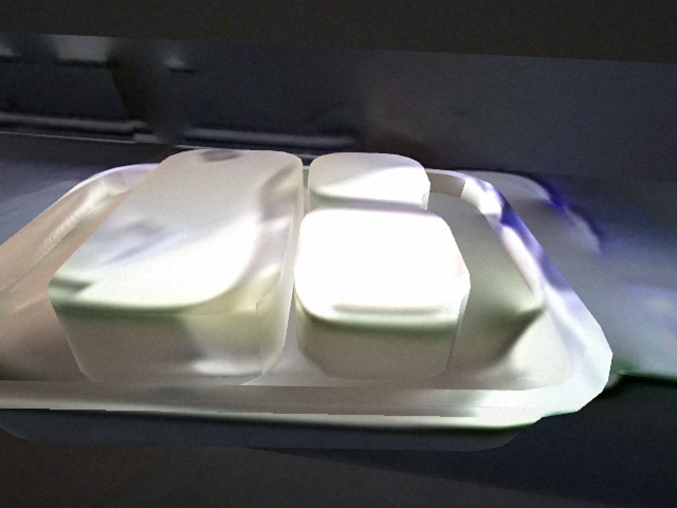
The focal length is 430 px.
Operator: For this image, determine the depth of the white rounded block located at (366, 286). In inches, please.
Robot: 5.5
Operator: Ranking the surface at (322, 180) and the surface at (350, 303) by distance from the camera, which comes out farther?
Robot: surface at (322, 180)
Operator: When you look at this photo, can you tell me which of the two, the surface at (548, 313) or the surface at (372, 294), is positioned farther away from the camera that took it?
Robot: surface at (548, 313)
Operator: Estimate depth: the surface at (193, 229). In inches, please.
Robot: 6.6
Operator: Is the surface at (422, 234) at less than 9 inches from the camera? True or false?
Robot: true
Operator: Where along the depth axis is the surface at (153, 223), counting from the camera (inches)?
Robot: 6.7
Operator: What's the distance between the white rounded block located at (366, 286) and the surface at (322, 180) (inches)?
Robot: 3.4
